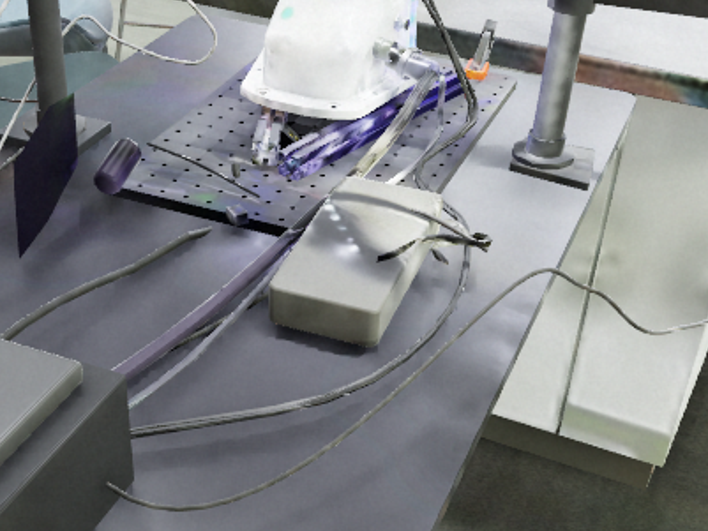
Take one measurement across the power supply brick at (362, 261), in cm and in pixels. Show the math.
Real span ≈ 10.2 cm
Opposite edges: (305, 230), (408, 287)
Span in pixels = √((408 − 305)² + (287 − 230)²) = 118 px
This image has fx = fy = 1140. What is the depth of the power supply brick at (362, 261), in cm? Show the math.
Depth = focal length × real span ÷ span in pixels = 1140 × 10.2 ÷ 118 = 98.5 cm
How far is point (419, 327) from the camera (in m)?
0.96
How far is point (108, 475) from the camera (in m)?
0.75
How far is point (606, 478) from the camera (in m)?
2.28
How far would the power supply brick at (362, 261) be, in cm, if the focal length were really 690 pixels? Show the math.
Depth = focal length × real span ÷ span in pixels = 690 × 10.2 ÷ 118 = 59.6 cm
